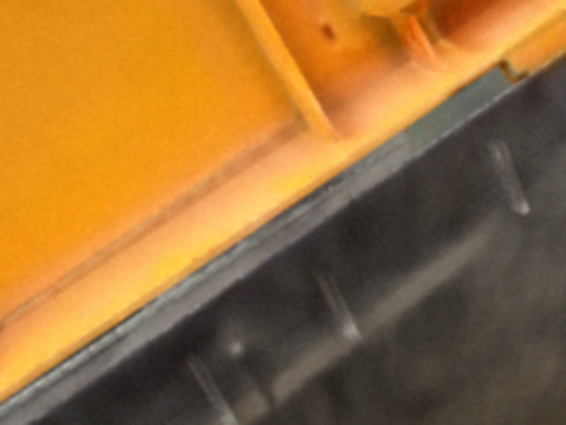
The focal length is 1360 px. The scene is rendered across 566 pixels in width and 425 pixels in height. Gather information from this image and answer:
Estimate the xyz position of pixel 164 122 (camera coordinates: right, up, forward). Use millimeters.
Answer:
(-28, 21, 324)

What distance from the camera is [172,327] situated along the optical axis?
0.302m

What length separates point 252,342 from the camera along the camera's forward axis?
0.312 meters

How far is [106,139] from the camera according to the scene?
1.049 ft

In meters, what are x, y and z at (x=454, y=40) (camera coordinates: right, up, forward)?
(0.044, 0.044, 0.348)

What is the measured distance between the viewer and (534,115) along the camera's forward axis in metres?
0.332

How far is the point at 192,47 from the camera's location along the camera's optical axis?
1.064 ft

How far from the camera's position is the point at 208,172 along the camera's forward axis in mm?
330

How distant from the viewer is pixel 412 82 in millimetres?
340

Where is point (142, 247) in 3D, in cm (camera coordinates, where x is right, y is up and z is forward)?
(-3.3, -0.8, 32.5)

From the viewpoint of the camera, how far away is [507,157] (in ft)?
1.045

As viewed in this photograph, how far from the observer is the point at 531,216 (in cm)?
33.6
